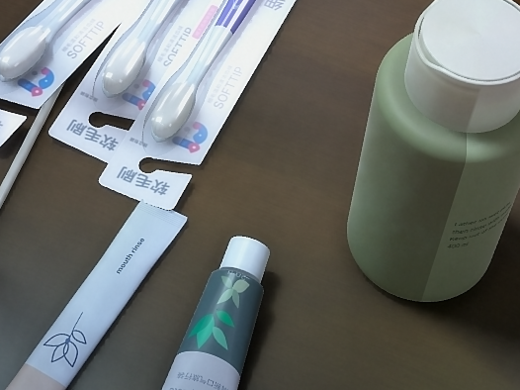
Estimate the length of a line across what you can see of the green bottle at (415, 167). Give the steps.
Actual span ≈ 6.8 cm
Edge pixels: (361, 152), (515, 196)
Span in the image = √((515 − 361)² + (196 − 152)²) = 160 px
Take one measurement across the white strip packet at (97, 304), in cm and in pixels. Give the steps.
Actual span ≈ 2.3 cm
Edge pixels: (77, 290), (116, 317)
Span in the image = √((116 − 77)² + (317 − 290)²) = 47 px
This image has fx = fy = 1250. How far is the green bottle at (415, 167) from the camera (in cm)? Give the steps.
Distance from the camera = focal length × actual span ÷ span in the image = 1250 × 6.8 ÷ 160 = 53.1 cm
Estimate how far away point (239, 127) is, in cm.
64.2
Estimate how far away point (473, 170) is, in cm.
49.5
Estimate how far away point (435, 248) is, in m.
0.544
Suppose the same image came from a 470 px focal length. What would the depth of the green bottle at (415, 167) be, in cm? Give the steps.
Distance from the camera = focal length × actual span ÷ span in the image = 470 × 6.8 ÷ 160 = 20.0 cm
